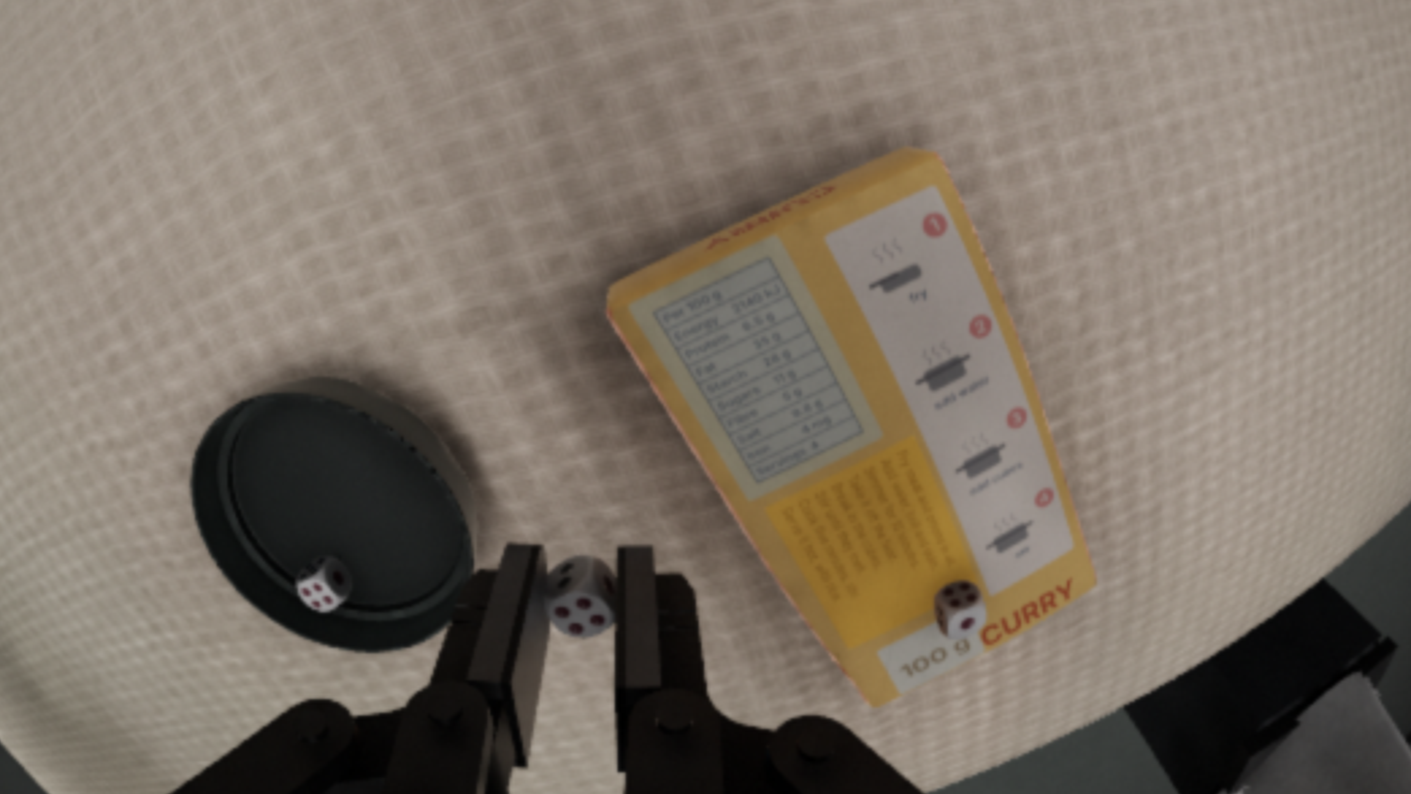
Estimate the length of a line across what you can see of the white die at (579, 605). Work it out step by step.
Physical size ≈ 1.6 cm
Edge pixels: (579, 555), (579, 636)
Size in pixels = 636 − 555 = 81 px
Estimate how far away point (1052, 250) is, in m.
0.153
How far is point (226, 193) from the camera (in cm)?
14.5
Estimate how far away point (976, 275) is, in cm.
13.6
